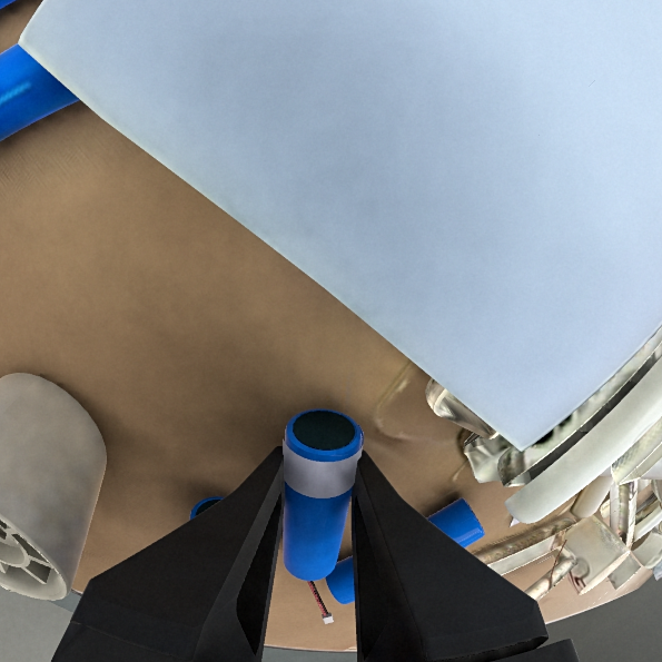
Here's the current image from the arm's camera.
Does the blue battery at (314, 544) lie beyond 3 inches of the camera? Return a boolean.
True
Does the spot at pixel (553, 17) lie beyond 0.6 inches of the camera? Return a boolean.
True
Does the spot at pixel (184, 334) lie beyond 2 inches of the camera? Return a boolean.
True
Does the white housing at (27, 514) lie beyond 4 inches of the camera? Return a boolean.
False
